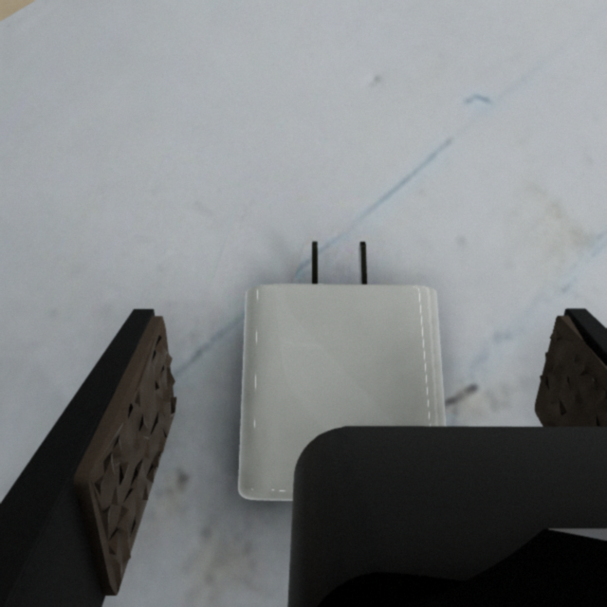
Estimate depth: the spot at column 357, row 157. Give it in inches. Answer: Around 6.9 inches.
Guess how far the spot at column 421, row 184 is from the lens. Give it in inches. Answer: Around 6.8 inches.
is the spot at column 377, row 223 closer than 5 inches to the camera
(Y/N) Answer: N.
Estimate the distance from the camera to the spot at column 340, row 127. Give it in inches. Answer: Around 7.0 inches.
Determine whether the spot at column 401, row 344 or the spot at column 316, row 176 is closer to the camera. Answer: The spot at column 401, row 344.
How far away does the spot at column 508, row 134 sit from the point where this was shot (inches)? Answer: Around 7.0 inches.
